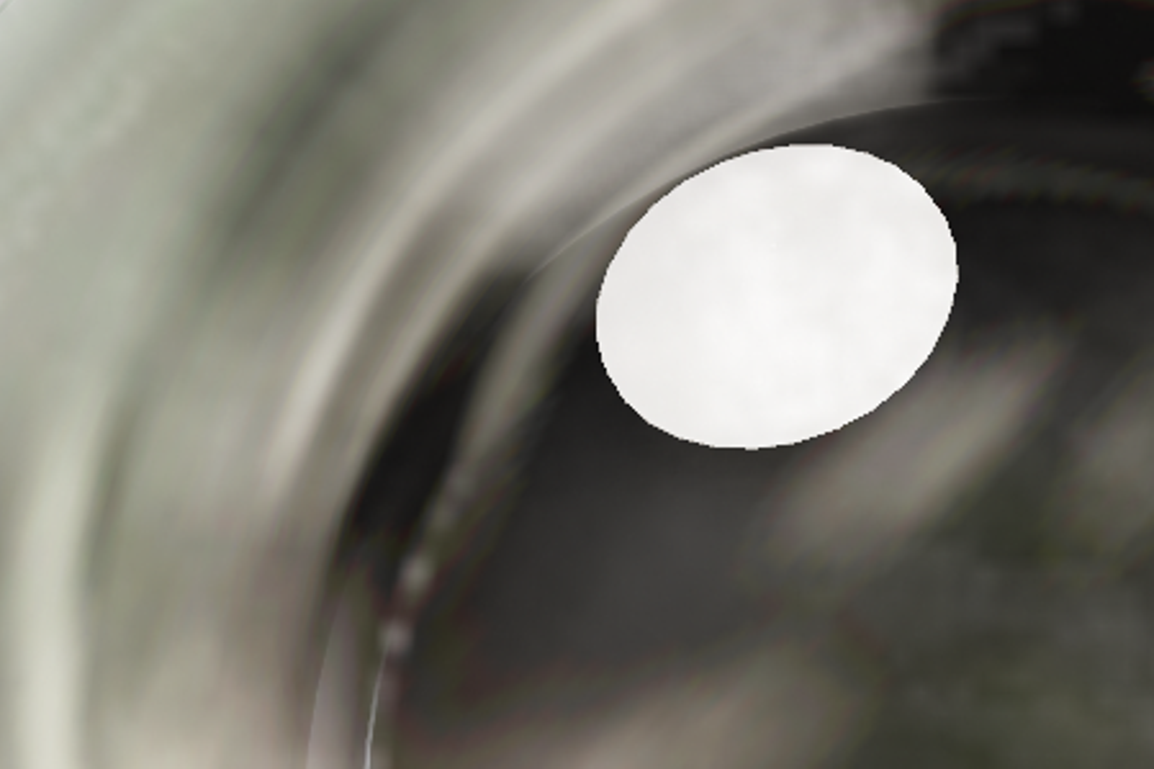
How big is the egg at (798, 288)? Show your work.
Physical span ≈ 5.1 cm
Edges: (601, 354), (950, 238)
Apparent span = √((950 − 601)² + (354 − 238)²) = 368 px
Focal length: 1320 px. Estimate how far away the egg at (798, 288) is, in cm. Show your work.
Depth = focal length × physical span ÷ apparent span = 1320 × 5.1 ÷ 368 = 18.3 cm
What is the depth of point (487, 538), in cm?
21.2
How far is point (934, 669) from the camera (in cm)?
19.7
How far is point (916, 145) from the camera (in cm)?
21.0
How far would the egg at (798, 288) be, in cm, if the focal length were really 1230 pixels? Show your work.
Depth = focal length × physical span ÷ apparent span = 1230 × 5.1 ÷ 368 = 17.0 cm
